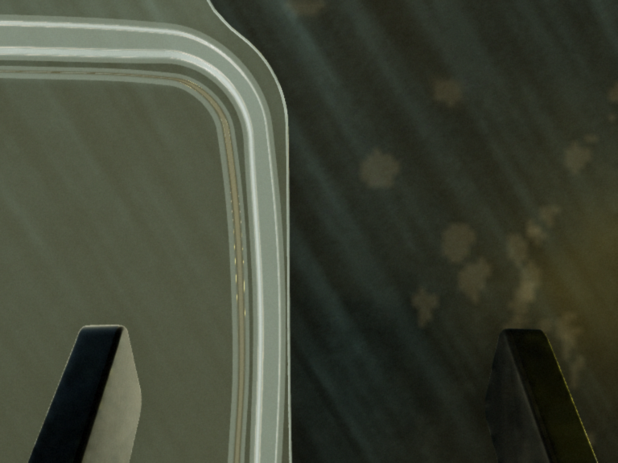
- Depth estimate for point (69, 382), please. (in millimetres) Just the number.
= 100
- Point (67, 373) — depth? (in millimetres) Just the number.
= 101
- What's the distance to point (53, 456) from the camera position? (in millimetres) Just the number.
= 90
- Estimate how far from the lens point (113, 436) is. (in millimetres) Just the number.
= 105
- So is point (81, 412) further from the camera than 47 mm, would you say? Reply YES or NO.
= YES
